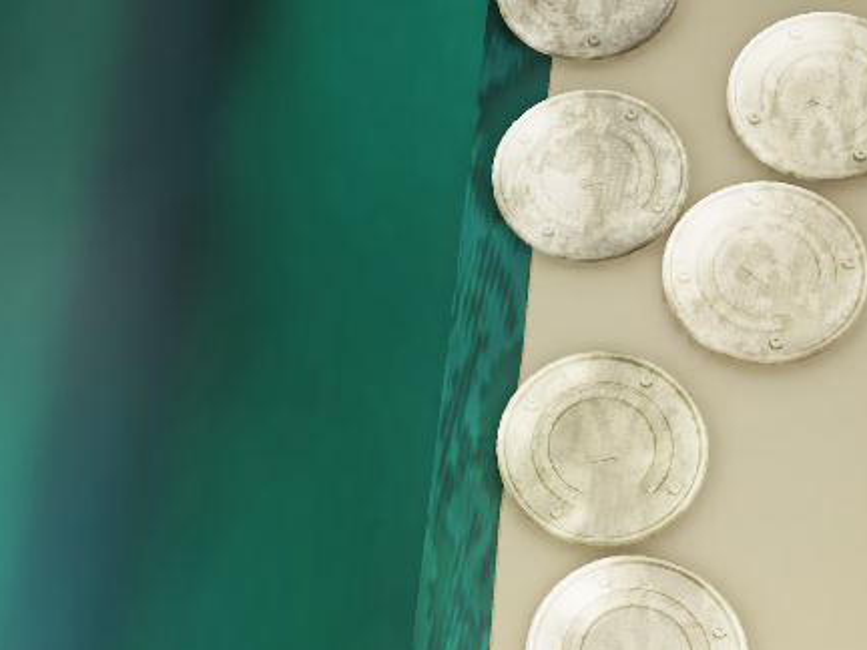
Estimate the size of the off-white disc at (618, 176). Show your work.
Real span ≈ 11.4 cm
Endpoints: (492, 176), (688, 176)
Span in the image = 688 − 492 = 196 px
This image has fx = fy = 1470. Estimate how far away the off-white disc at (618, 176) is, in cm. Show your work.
Distance = focal length × real span ÷ span in the image = 1470 × 11.4 ÷ 196 = 85.5 cm
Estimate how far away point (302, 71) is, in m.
0.94
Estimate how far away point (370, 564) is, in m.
0.82
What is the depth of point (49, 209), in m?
0.92
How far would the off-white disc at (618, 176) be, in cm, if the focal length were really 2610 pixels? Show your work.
Distance = focal length × real span ÷ span in the image = 2610 × 11.4 ÷ 196 = 151.8 cm
